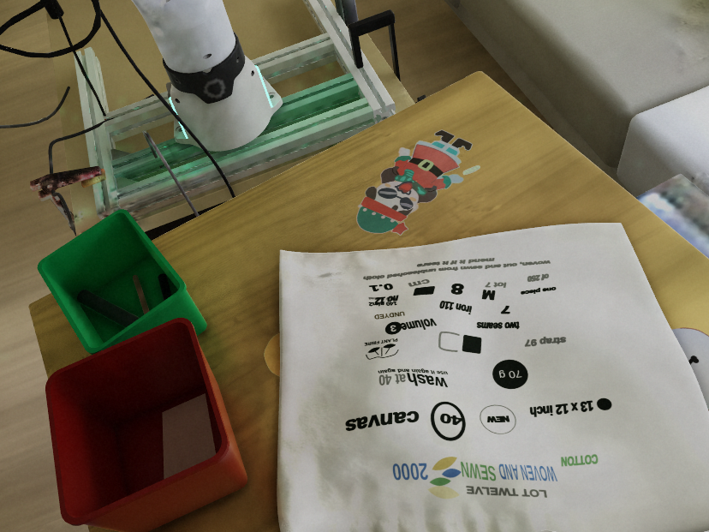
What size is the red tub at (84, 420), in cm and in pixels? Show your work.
True span ≈ 15.1 cm
Opposite edges: (98, 352), (169, 521)
Apparent span = √((169 − 98)² + (521 − 352)²) = 183 px
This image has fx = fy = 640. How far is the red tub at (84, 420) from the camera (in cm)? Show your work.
Depth = focal length × true span / apparent span = 640 × 15.1 / 183 = 52.8 cm
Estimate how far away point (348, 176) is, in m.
0.73
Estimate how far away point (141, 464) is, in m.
0.57
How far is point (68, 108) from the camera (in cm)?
125.2
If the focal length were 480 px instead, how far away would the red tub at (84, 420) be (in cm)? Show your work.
Depth = focal length × true span / apparent span = 480 × 15.1 / 183 = 39.6 cm
